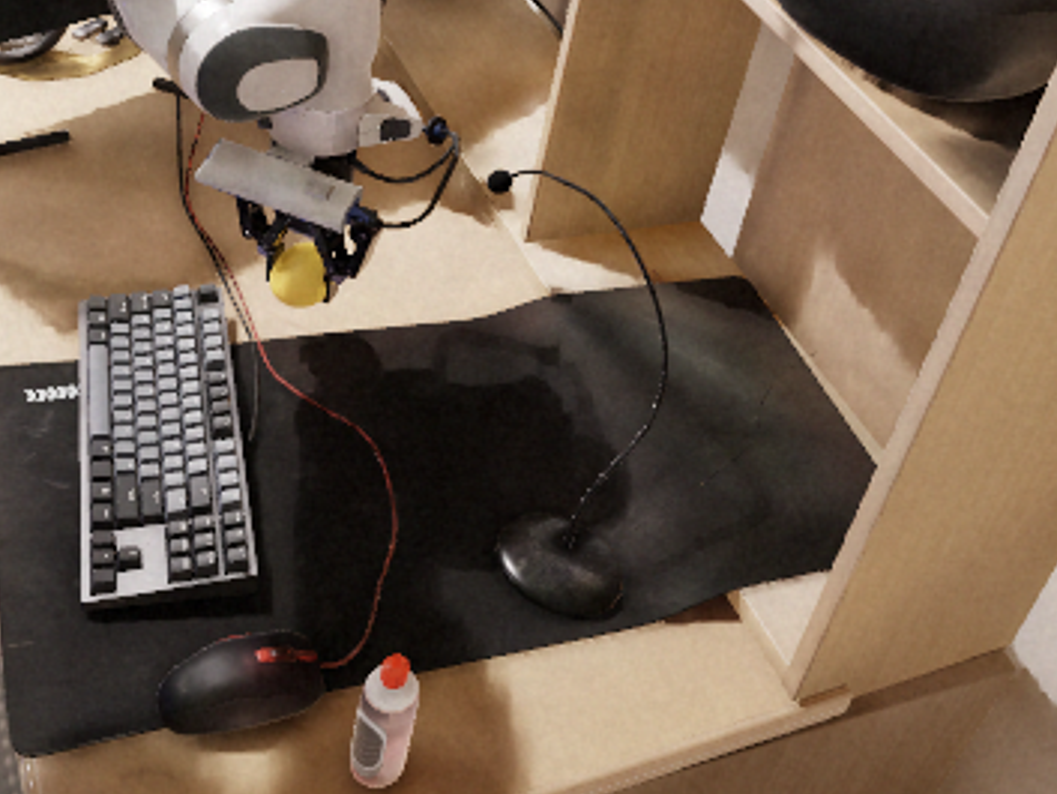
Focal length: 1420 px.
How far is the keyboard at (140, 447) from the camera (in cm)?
116.1
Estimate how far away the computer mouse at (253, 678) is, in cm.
100.2
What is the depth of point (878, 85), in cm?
104.1
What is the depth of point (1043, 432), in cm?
109.6
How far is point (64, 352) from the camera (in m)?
1.314
